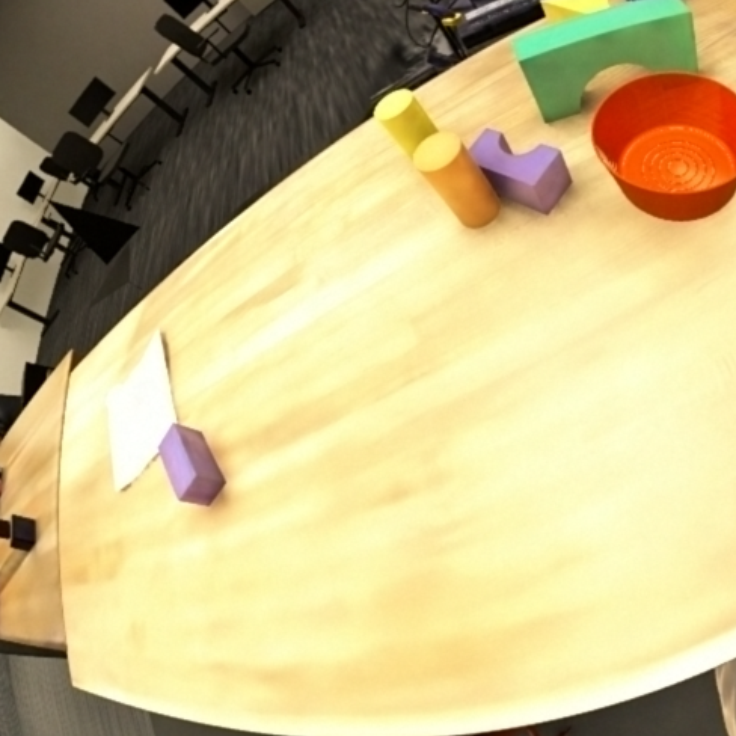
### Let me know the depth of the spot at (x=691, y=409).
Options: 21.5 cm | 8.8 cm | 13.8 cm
21.5 cm

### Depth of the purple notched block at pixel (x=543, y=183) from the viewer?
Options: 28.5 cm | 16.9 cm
28.5 cm

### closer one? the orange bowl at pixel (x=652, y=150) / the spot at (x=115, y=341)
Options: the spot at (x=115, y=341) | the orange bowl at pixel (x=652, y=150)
the orange bowl at pixel (x=652, y=150)

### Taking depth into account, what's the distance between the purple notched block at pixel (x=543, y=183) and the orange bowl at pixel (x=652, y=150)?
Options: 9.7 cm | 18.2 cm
9.7 cm

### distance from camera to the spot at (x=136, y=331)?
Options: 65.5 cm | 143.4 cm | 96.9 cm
65.5 cm

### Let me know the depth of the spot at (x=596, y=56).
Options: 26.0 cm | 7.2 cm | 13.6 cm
26.0 cm

